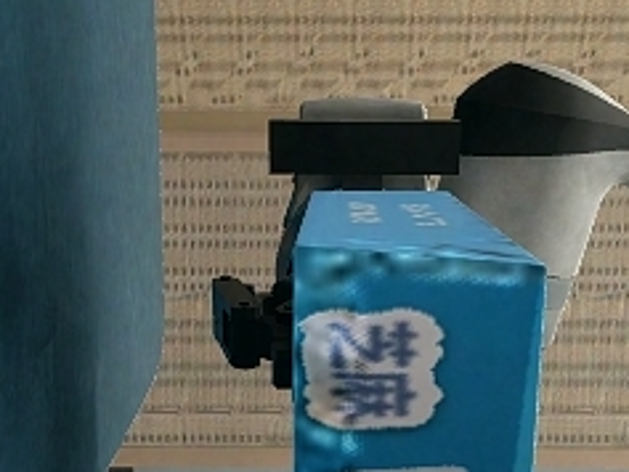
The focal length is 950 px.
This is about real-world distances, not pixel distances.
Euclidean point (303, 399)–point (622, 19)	4.0 ft.
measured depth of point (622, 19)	4.2 ft.
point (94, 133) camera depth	2.3 ft.
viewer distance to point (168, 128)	4.5 ft.
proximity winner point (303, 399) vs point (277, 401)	Point (303, 399).
